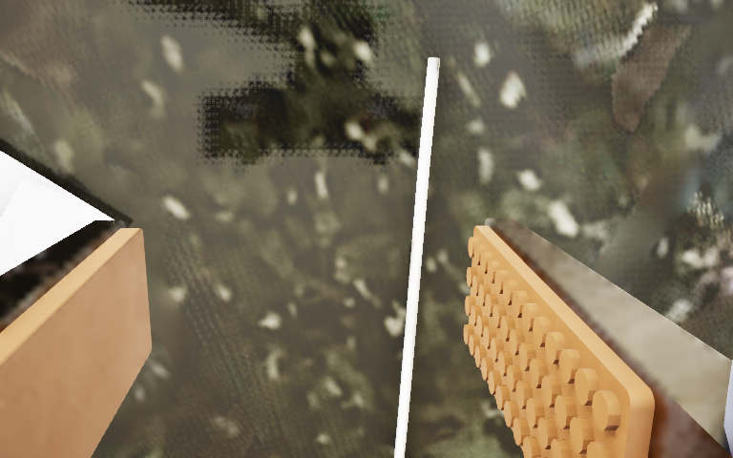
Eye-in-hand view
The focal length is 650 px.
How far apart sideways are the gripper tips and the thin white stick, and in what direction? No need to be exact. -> 3 centimeters right
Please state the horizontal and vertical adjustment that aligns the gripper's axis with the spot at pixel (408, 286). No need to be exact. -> 3 centimeters right, 3 centimeters down
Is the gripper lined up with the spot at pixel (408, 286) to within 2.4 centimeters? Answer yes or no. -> no
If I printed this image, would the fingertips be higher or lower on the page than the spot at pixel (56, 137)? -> lower
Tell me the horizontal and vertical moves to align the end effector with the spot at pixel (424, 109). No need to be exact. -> 3 centimeters right, 2 centimeters up
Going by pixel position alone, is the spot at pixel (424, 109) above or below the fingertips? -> above
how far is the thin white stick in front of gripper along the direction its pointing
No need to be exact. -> 9 centimeters
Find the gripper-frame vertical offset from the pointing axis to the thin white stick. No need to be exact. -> 7 centimeters down
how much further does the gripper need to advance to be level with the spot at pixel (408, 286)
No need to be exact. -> 9 centimeters
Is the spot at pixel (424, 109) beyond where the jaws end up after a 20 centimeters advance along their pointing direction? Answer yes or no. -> no
